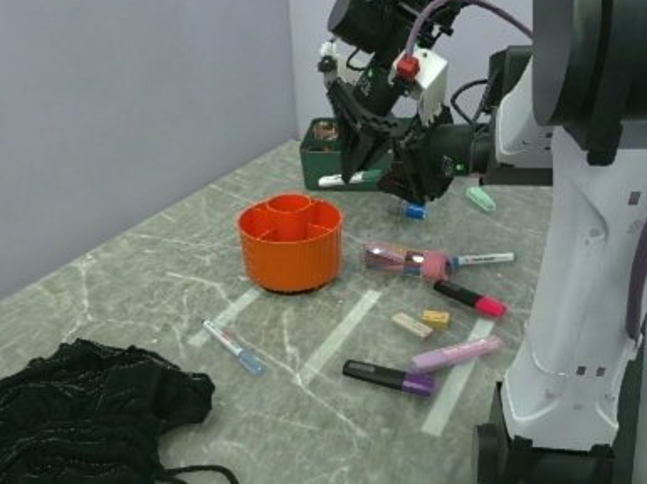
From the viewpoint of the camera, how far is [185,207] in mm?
1049

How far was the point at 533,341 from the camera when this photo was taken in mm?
320

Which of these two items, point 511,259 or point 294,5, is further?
point 294,5

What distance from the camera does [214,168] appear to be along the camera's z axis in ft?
3.79

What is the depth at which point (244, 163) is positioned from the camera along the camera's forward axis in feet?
4.08

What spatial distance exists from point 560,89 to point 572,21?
0.03 m

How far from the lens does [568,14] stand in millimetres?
222

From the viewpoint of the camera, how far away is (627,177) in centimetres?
24.0

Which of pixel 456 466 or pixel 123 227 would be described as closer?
pixel 456 466

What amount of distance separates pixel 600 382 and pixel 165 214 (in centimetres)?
87.1

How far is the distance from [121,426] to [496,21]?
1.01 m

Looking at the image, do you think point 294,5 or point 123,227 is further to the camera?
point 294,5

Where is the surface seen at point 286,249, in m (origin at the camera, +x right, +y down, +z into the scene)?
(-0.049, 0.012, 0.711)

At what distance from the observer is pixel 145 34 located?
0.94 m

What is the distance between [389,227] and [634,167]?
27.87 inches

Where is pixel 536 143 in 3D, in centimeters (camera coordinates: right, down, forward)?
(15.9, -7.2, 40.9)

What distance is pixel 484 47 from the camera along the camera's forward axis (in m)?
1.13
